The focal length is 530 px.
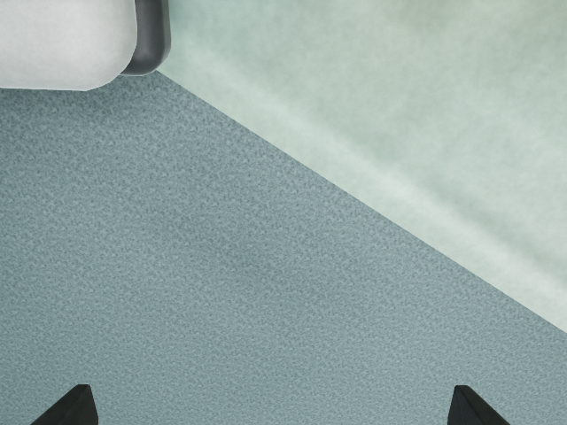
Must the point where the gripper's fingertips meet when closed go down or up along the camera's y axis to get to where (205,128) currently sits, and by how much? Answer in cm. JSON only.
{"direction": "up", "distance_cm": 13.4}

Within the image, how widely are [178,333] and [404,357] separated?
29.7 cm

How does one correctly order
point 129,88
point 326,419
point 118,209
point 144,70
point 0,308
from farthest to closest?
1. point 326,419
2. point 0,308
3. point 118,209
4. point 129,88
5. point 144,70

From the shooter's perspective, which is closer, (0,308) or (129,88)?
(129,88)

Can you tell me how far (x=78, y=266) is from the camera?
64.3 centimetres

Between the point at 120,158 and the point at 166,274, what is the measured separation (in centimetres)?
15.4

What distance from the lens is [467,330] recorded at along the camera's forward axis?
67.7 cm

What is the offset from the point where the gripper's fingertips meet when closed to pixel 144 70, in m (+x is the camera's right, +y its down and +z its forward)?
(-0.110, -0.163, 0.301)

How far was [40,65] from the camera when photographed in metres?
0.343

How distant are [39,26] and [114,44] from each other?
0.150 feet

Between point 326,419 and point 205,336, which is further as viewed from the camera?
point 326,419

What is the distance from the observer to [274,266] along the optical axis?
636mm

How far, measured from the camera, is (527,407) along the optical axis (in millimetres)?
741

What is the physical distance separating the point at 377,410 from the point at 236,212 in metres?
0.366

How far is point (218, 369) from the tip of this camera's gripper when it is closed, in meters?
0.615

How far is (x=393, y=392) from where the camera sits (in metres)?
0.733

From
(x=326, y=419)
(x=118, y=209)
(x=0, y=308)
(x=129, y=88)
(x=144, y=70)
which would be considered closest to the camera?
(x=144, y=70)

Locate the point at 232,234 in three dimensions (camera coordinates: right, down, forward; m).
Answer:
(-0.059, 0.025, 0.616)

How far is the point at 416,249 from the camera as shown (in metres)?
0.620

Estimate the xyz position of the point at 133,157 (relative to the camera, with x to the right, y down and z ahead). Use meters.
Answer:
(-0.161, -0.059, 0.572)

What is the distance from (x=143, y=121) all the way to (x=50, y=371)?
15.62 inches

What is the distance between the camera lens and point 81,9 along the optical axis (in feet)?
1.076

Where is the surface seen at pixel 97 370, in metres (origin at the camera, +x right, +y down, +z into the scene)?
(-0.254, 0.215, 0.725)

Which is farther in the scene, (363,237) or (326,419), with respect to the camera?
(326,419)

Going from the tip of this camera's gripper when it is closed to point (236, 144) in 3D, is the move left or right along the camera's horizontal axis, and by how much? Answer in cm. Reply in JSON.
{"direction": "left", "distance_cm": 4.6}

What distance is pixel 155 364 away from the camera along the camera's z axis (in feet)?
2.352

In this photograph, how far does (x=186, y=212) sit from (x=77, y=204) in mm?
123
